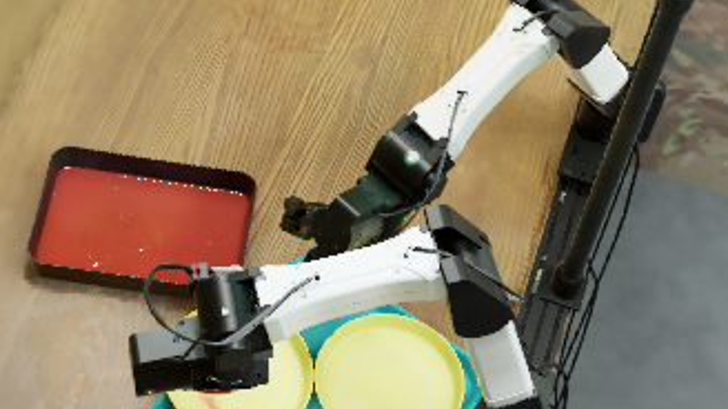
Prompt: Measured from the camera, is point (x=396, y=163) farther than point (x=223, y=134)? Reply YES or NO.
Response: NO.

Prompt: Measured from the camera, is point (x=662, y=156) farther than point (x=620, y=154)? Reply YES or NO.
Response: YES.

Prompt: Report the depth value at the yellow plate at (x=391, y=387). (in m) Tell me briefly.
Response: Its depth is about 2.18 m.

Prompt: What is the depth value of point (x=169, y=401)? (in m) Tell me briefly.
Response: It's roughly 2.13 m from the lens.

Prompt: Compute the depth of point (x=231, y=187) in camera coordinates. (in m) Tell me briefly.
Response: The depth is 2.31 m.

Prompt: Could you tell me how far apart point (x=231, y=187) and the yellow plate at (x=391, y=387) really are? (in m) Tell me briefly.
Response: Just about 0.35 m.

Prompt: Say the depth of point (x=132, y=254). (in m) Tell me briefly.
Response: About 2.24 m.

